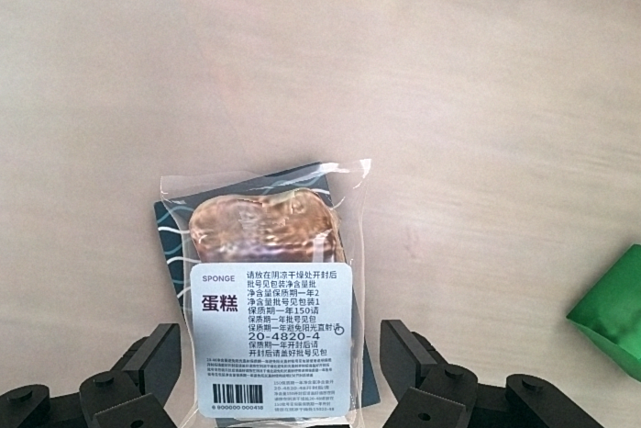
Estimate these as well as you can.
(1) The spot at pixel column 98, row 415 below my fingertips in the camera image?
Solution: yes
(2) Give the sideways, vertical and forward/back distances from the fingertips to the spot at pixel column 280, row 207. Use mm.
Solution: 0 millimetres left, then 53 millimetres up, then 18 millimetres forward
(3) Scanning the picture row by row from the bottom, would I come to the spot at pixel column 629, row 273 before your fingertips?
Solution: no
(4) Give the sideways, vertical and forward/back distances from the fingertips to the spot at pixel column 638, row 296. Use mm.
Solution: 199 millimetres right, then 1 millimetre up, then 45 millimetres forward
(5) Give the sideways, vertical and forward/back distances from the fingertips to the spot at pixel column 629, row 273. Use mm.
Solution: 205 millimetres right, then 10 millimetres up, then 57 millimetres forward
